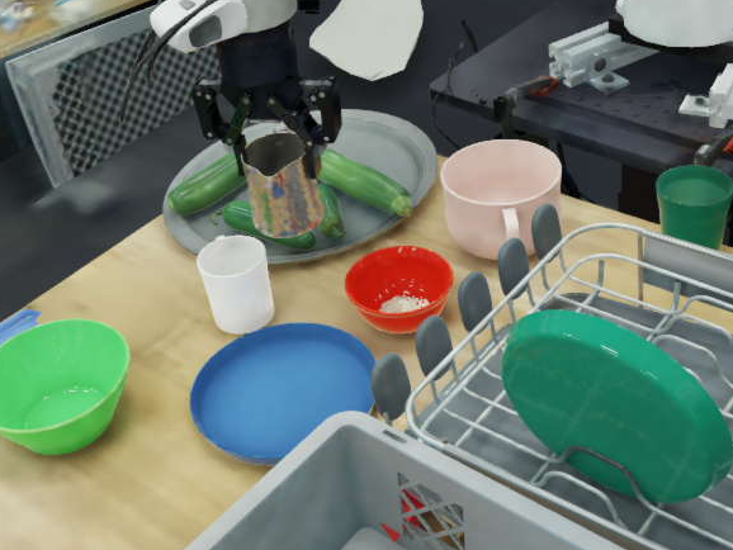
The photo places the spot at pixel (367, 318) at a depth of 43.4 inches.
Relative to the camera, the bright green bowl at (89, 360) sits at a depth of 43.4 inches.
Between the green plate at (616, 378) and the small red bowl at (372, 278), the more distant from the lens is the small red bowl.
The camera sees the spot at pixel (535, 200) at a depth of 44.9 inches.
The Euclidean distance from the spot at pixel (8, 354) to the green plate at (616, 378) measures 24.1 inches.
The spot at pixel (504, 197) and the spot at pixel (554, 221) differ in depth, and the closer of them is the spot at pixel (554, 221).
